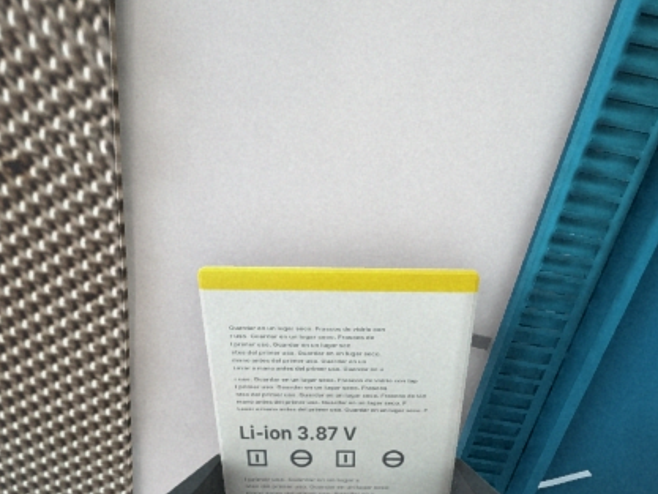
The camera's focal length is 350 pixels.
distance camera the spot at pixel (x=115, y=150)
111 millimetres
In terms of distance to the camera, which is greater: the white battery at (x=363, y=414) or the spot at pixel (x=583, y=480)?
the spot at pixel (x=583, y=480)
nearer the camera? the spot at pixel (x=100, y=92) or the spot at pixel (x=376, y=362)
the spot at pixel (x=376, y=362)
From this vantage point, how far off is the spot at pixel (x=458, y=335)?
79 millimetres
